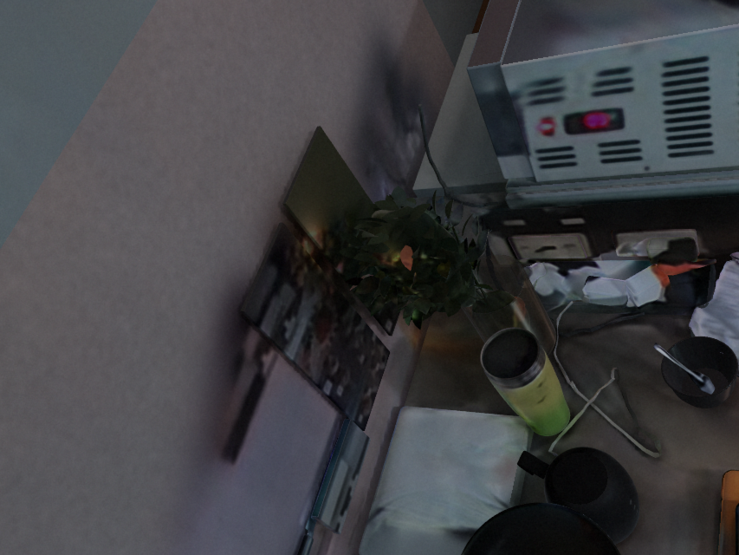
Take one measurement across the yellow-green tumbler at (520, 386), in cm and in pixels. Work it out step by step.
Actual size ≈ 8.4 cm
Endpoints: (503, 398), (552, 365)
Size in the image = sqrt((552 - 503)^2 + (398 - 365)^2) = 59 px
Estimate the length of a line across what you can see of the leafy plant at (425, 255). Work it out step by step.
Actual size ≈ 21.9 cm
Endpoints: (348, 284), (487, 233)
Size in the image = sqrt((487 - 348)^2 + (284 - 233)^2) = 148 px
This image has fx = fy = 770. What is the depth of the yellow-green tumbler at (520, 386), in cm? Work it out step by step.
Depth = focal length * actual size / size in the image = 770 * 8.4 / 59 = 109.6 cm
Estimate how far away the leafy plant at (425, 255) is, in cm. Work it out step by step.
Depth = focal length * actual size / size in the image = 770 * 21.9 / 148 = 113.9 cm
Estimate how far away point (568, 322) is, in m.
1.302
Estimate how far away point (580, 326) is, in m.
1.287
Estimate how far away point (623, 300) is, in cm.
120.9
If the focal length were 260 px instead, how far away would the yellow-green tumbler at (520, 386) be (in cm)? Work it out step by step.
Depth = focal length * actual size / size in the image = 260 * 8.4 / 59 = 37.0 cm
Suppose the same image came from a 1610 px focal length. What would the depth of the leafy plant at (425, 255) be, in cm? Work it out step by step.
Depth = focal length * actual size / size in the image = 1610 * 21.9 / 148 = 238.2 cm
